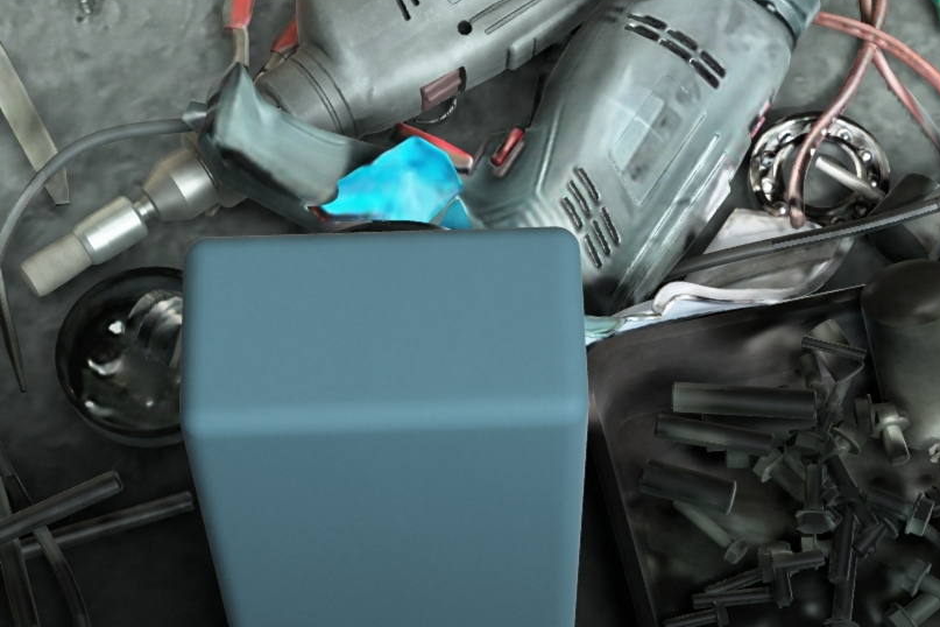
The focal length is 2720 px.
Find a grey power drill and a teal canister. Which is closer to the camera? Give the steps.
Grey power drill: pixel (670, 76), depth ≈ 112.2 cm
Teal canister: pixel (457, 384), depth ≈ 84.0 cm
Comparison: 84.0 < 112.2
Answer: teal canister
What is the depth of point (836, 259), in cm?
112.9
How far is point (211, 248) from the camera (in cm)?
86.1
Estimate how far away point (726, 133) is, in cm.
113.4
